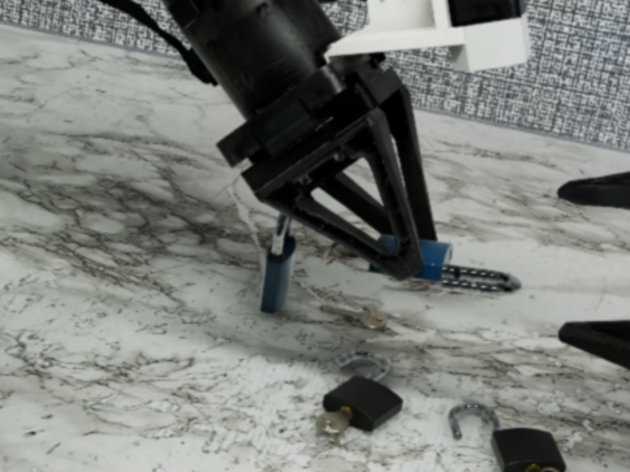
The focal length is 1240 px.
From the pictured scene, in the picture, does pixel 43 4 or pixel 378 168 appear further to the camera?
pixel 43 4

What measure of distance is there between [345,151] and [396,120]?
2.47 inches

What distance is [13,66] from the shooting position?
1.043 metres

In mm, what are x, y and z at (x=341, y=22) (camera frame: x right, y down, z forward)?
(24, -192, 1119)

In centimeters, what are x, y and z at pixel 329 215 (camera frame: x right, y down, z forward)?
(0.7, -1.0, 57.0)

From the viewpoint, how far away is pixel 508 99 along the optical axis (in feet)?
3.631

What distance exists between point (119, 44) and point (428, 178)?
13.56 inches

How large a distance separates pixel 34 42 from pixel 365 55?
1.873 ft

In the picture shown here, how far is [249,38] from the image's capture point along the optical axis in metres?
0.554

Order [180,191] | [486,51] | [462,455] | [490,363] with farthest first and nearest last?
[180,191], [490,363], [462,455], [486,51]

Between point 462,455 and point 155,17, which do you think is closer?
point 462,455

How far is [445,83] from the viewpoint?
3.654 feet

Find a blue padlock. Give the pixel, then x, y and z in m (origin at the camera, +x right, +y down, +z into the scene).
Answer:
[284, 237], at (-0.018, 0.001, 0.740)

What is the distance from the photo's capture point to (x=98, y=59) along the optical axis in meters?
1.088

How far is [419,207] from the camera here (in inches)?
23.87

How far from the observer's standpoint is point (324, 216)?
56.5 cm

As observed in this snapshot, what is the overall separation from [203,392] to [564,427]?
196 mm

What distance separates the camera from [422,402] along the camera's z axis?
66.9 cm
